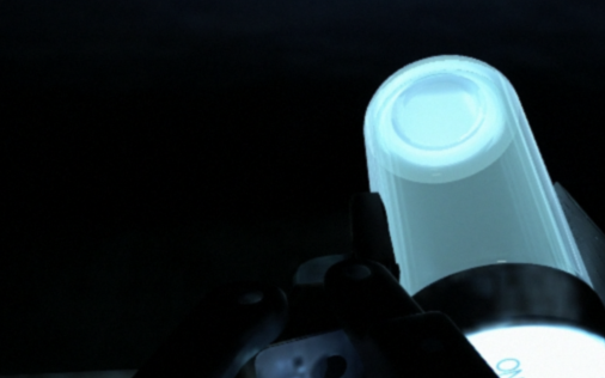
Out of point x=552, y=59 and point x=300, y=219, which is closer in? Answer: Point x=552, y=59.
How far does the camera sit from point x=519, y=278 (centimeters)? Answer: About 12.8 centimetres.
In the actual world, point x=367, y=281 is how far from point x=306, y=221 (centimeters)? Answer: About 26.8 centimetres.
Let me check the distance from point x=300, y=219 to point x=519, y=278. (in centimeters) Answer: About 26.5 centimetres.
what depth is point x=599, y=347 at
(in centimeters) Answer: About 12.5 centimetres.
Point x=367, y=281 further away than point x=306, y=221? (Y/N) Answer: N.
How much distance separates the camera from point x=327, y=280 (centimeters)? Answer: About 12.3 centimetres.
Work out how far point x=599, y=347 is from point x=327, y=280. (in centimeters) Answer: About 4.9 centimetres.
